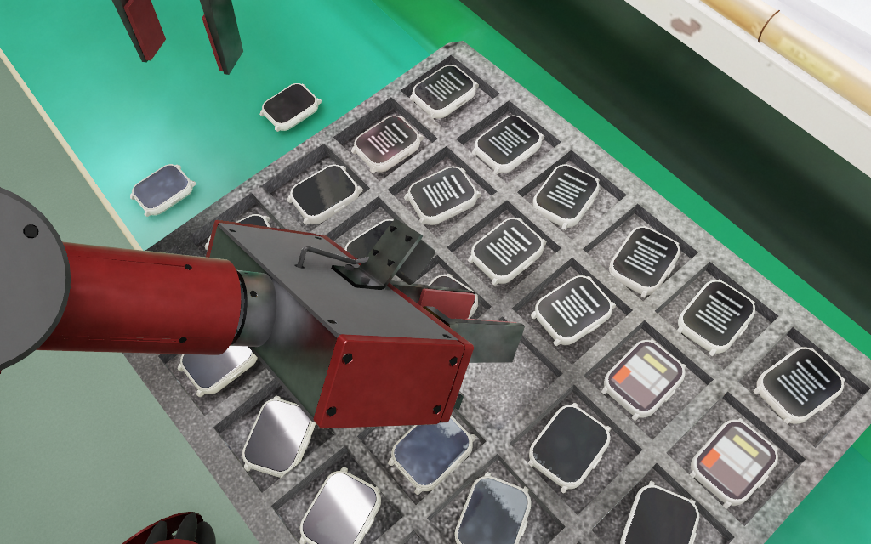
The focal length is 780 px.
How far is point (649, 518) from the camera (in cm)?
46.8
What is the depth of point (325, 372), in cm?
33.8
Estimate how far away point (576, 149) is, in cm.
60.7
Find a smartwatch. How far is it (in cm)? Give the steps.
Position in the image: (486, 523)
Opposite edges: (464, 504), (525, 528)
Size in the image = √((525 − 464)² + (528 − 504)²) = 66 px
True size ≈ 3.9 cm
Distance = focal length × true size / size in the image = 780 × 3.9 / 66 = 46.1 cm
